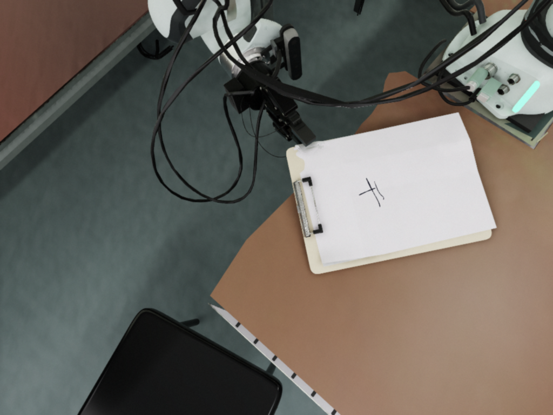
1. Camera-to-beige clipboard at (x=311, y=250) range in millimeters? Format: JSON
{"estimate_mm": 577}
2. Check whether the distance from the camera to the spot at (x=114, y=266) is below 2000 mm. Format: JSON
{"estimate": true}
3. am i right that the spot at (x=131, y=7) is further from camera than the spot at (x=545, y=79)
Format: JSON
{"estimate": true}
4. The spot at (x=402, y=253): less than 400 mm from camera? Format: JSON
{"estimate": false}
